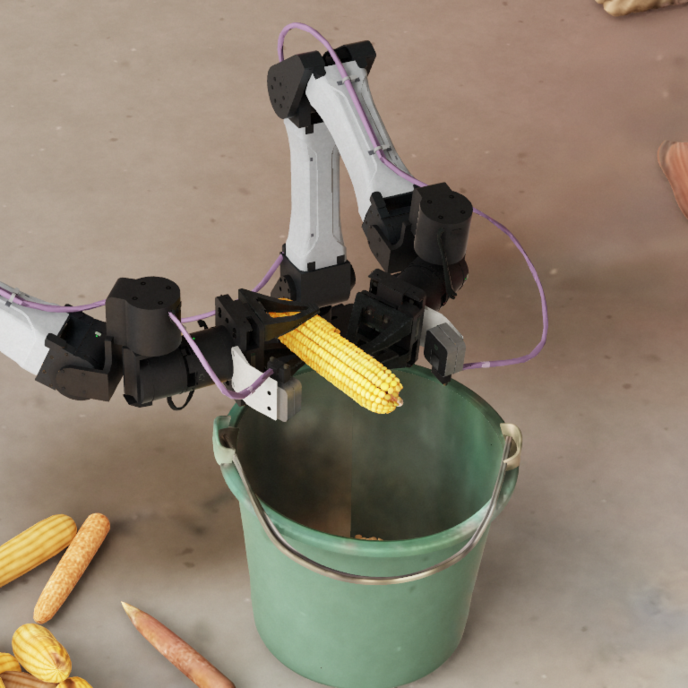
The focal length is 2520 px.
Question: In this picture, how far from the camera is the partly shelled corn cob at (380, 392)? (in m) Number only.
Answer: 2.51

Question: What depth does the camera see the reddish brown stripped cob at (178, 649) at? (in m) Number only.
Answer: 2.72

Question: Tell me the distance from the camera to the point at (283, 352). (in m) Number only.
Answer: 2.63

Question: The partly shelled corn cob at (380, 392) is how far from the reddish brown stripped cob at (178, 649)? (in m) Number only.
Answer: 0.41

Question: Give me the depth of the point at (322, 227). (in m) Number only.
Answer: 3.00

